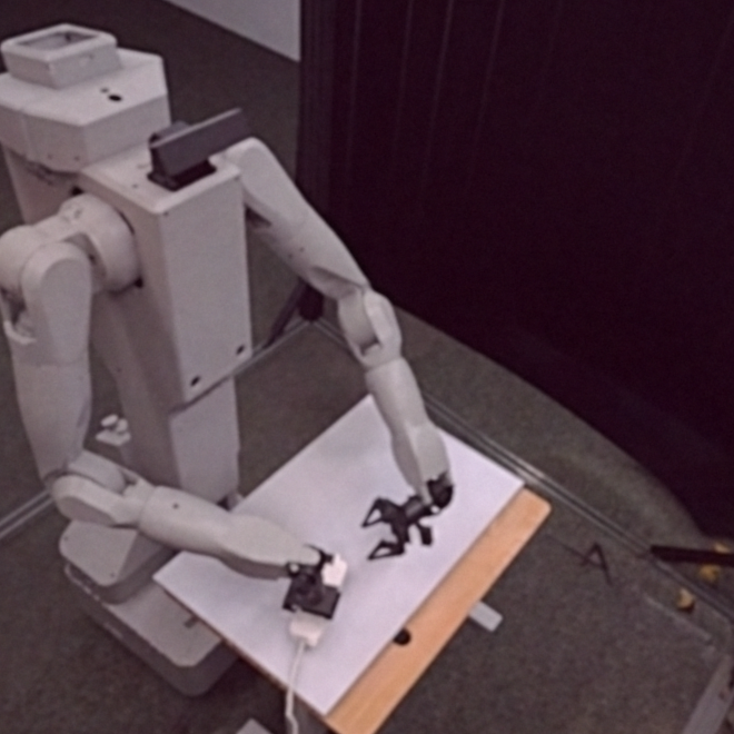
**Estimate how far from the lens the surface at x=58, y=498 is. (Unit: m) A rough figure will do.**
1.4 m

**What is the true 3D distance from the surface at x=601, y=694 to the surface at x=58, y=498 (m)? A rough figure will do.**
1.7 m

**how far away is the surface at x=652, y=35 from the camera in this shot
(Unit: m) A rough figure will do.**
2.3 m

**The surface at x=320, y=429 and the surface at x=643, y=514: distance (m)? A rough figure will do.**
1.3 m

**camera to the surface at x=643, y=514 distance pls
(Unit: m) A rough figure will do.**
2.7 m

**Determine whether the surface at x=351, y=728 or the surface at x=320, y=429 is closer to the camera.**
The surface at x=351, y=728

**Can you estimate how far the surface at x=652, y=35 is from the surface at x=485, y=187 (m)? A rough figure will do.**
0.8 m

